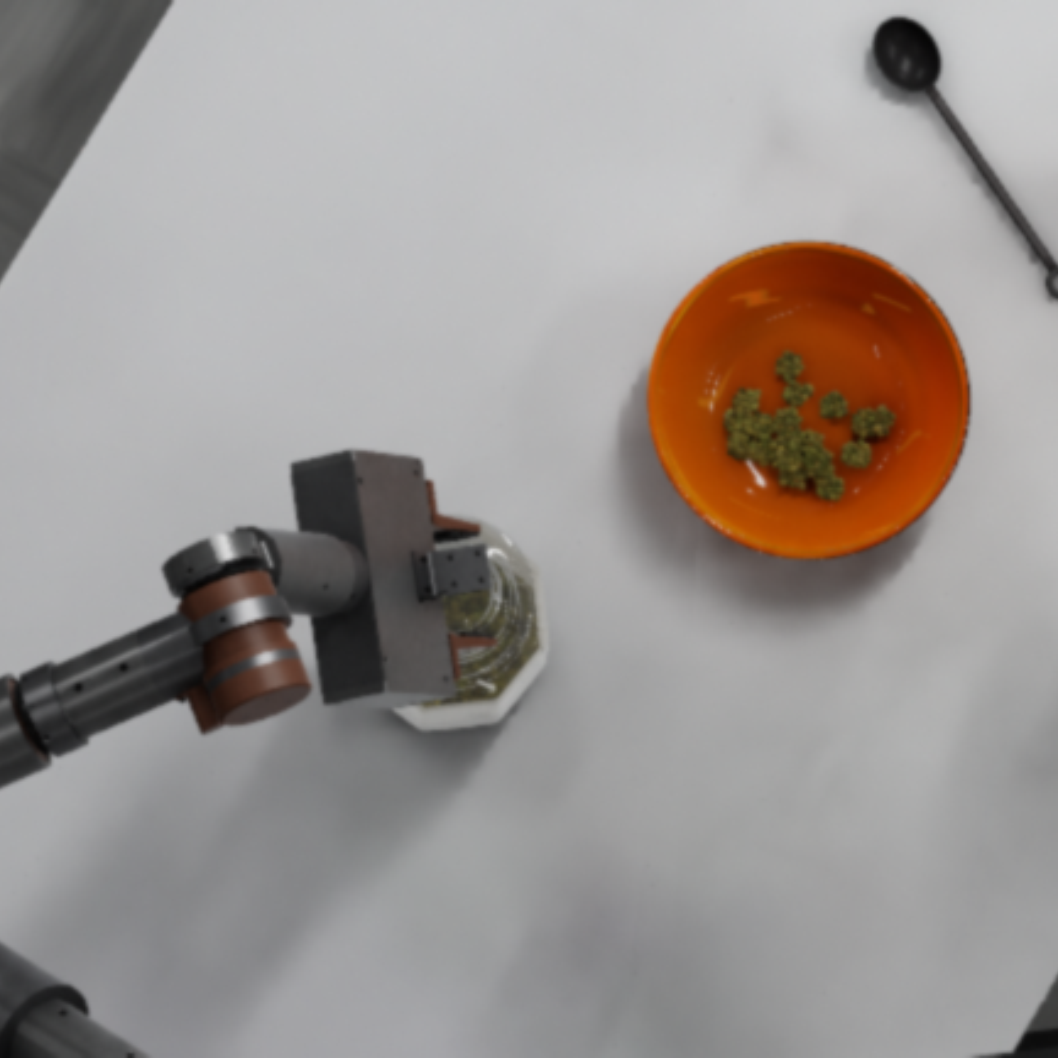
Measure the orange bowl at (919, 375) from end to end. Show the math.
Real span ~ 20.2 cm
Edges: (695, 286), (923, 514)
Span in pixels = sqrt((923 - 695)**2 + (514 - 286)**2) = 322 px
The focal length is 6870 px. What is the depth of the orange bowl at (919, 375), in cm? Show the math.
Depth = focal length * real span / span in pixels = 6870 * 20.2 / 322 = 431.0 cm
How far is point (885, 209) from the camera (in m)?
4.376
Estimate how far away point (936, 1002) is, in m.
4.302
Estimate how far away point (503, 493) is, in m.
4.352
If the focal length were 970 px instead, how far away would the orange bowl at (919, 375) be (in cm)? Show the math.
Depth = focal length * real span / span in pixels = 970 * 20.2 / 322 = 60.9 cm
